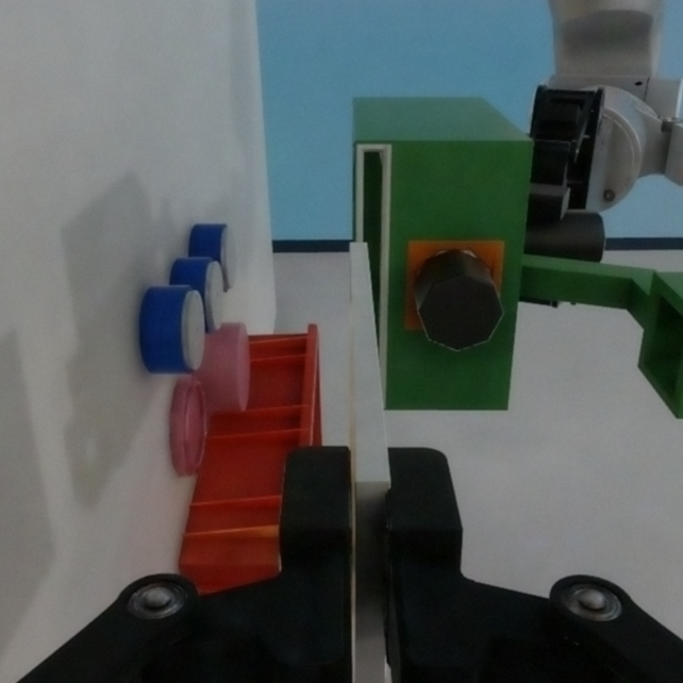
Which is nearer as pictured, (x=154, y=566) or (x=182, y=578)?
(x=182, y=578)

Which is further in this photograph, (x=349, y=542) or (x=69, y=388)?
(x=69, y=388)

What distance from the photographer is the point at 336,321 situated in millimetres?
1001

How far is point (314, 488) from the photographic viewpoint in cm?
8.8

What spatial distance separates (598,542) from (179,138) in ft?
1.64

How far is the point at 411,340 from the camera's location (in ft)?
0.78

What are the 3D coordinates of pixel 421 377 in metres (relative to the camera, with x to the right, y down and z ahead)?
(0.025, 0.011, 0.244)

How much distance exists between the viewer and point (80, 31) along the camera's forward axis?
0.29m

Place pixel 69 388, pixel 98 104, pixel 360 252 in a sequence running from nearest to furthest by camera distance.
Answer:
pixel 360 252 → pixel 69 388 → pixel 98 104

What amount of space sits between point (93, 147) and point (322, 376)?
2.028ft

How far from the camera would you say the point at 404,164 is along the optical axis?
0.708 feet

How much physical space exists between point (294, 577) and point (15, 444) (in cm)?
17.9

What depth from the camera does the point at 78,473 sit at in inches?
11.20

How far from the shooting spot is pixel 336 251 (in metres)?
1.16

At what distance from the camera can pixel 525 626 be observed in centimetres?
7.2

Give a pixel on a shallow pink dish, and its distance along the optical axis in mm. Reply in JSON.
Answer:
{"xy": [187, 416], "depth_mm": 427}

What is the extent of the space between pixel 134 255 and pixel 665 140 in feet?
0.94

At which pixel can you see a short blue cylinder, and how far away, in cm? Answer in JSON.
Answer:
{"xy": [159, 329], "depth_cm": 36.1}

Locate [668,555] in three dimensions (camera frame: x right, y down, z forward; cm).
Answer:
(28.4, 18.6, 67.6)

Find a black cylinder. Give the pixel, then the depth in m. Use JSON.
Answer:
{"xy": [462, 302], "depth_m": 0.210}
